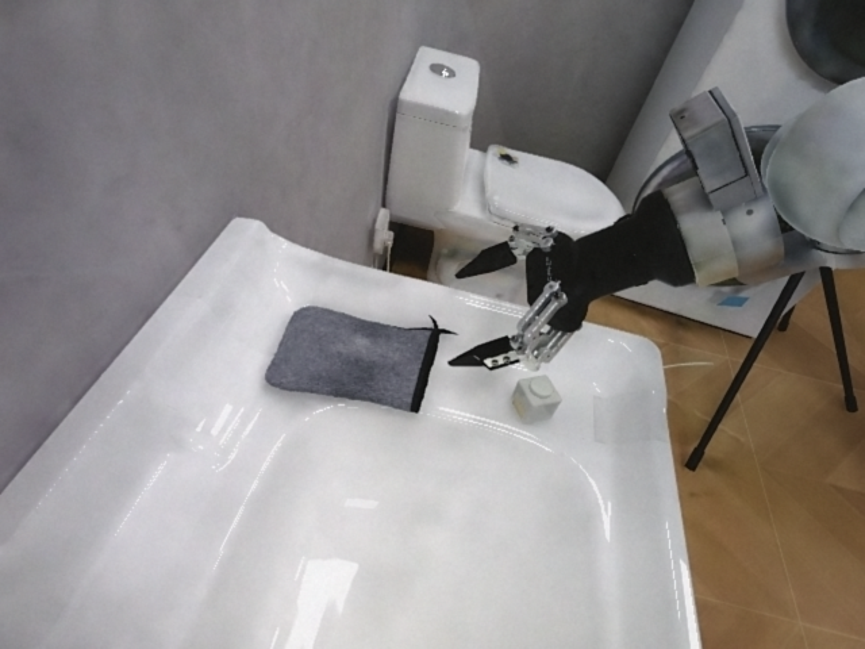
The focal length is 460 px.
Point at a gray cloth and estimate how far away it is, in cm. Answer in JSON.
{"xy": [310, 334], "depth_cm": 44.7}
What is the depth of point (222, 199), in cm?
46.8
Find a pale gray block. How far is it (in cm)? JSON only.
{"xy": [535, 391], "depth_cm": 42.1}
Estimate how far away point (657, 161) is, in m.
1.310
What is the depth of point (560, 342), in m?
0.341
